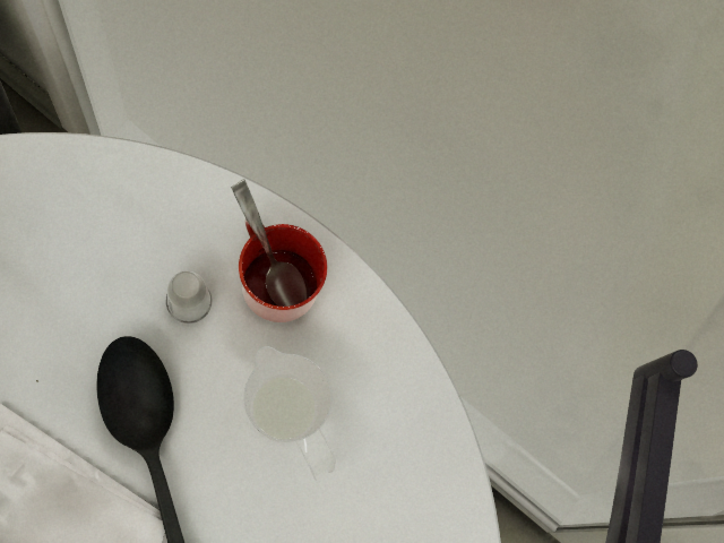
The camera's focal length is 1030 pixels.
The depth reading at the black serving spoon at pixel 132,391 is 40 inches.
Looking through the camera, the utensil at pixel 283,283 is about 41 inches away.
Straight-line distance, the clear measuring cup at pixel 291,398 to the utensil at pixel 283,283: 5 inches.
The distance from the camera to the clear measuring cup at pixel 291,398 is 41 inches.
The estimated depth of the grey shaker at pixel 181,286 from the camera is 39 inches.
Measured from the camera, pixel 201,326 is 41 inches away.
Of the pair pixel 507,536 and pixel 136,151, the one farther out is pixel 507,536.
